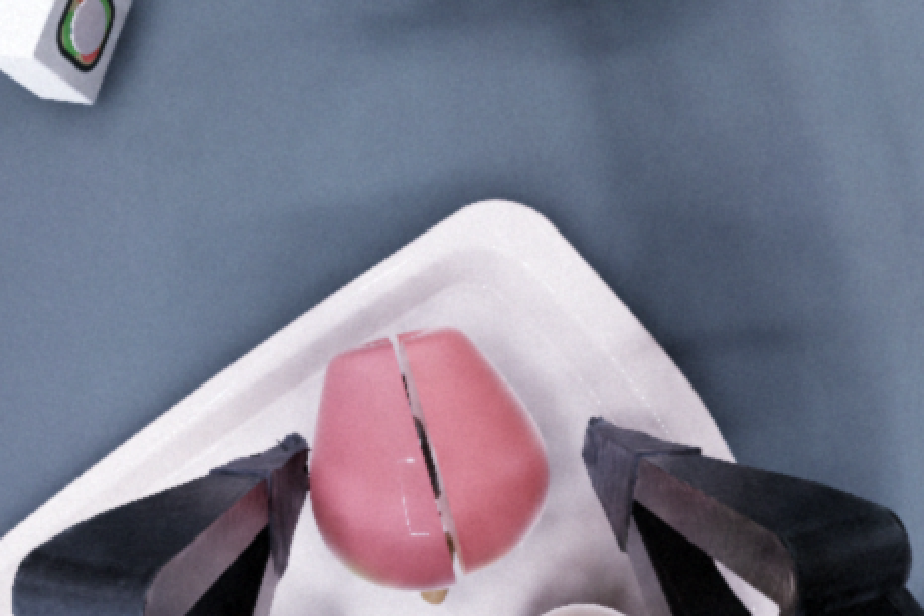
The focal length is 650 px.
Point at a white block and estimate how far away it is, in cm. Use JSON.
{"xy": [81, 19], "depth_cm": 15.1}
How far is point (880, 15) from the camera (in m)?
0.177
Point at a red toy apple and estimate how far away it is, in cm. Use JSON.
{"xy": [439, 455], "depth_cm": 11.2}
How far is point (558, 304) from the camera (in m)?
0.154
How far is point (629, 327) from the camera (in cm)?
15.3
